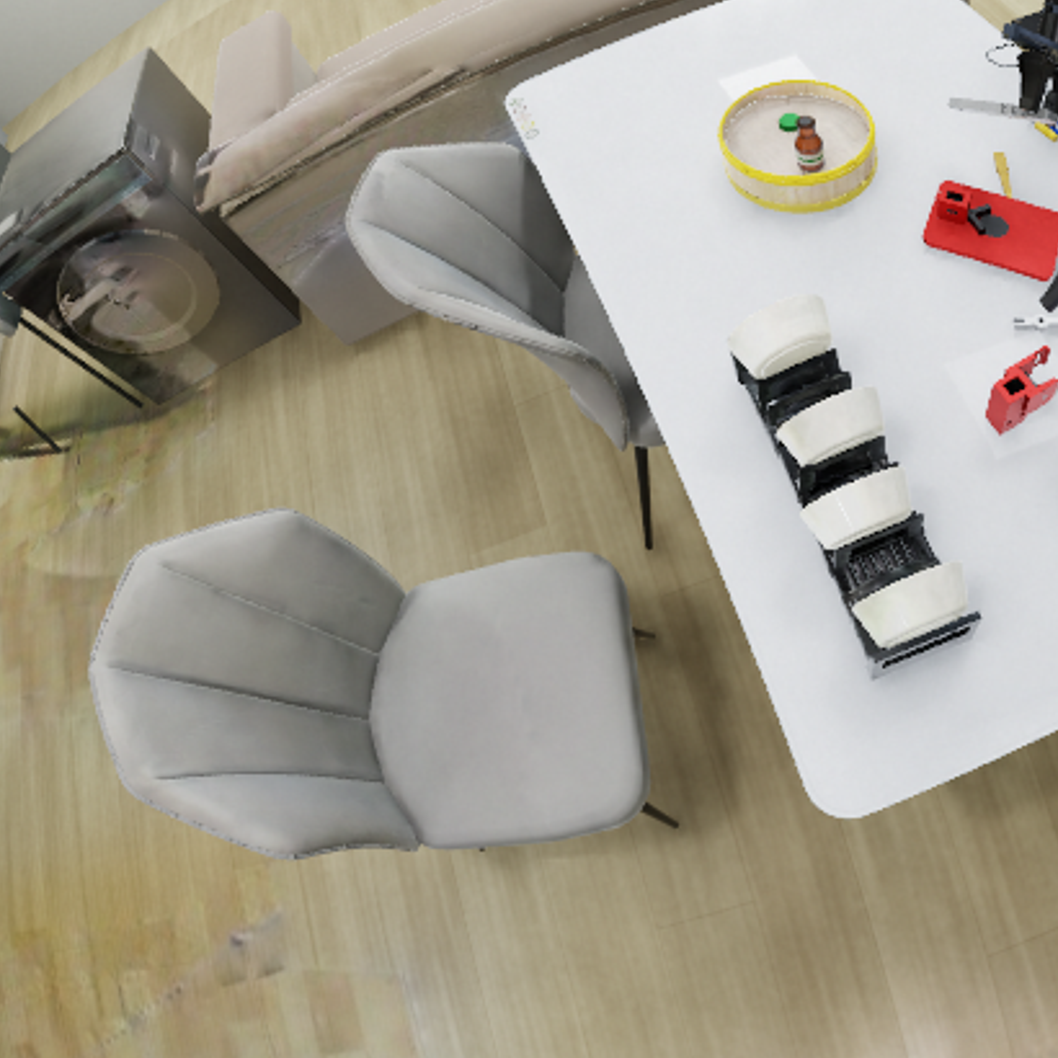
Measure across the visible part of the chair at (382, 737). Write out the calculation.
True size ≈ 42.6 cm
Edge pixels: (375, 560), (387, 848)
Apparent size = √((387 - 375)² + (848 - 560)²) = 288 px
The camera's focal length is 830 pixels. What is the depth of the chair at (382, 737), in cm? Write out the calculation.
Depth = focal length × true size / apparent size = 830 × 42.6 / 288 = 122.8 cm
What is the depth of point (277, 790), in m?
1.000
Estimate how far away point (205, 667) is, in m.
1.034
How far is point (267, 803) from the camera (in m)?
0.968
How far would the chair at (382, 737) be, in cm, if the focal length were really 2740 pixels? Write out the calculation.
Depth = focal length × true size / apparent size = 2740 × 42.6 / 288 = 405.3 cm
